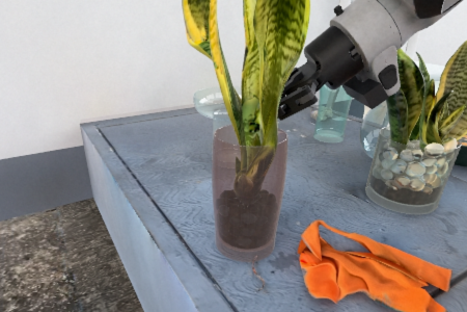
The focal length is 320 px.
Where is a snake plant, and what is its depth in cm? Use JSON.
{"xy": [281, 1], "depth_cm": 29.8}
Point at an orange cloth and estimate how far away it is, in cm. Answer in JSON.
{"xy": [393, 268], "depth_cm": 46.4}
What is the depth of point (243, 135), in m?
0.455
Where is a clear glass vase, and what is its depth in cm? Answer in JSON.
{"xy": [415, 183], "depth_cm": 58.8}
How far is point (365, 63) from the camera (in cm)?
42.9
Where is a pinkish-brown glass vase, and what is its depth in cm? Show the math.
Pixel: (249, 174)
Opposite edges: (212, 192), (283, 196)
Size in pixels = √((283 − 212)² + (196 − 192)²) = 71 px
Actual size ≈ 10.2 cm
Distance from the camera = focal length × actual size / size in pixels = 320 × 10.2 / 71 = 46.0 cm
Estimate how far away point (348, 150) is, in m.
0.905
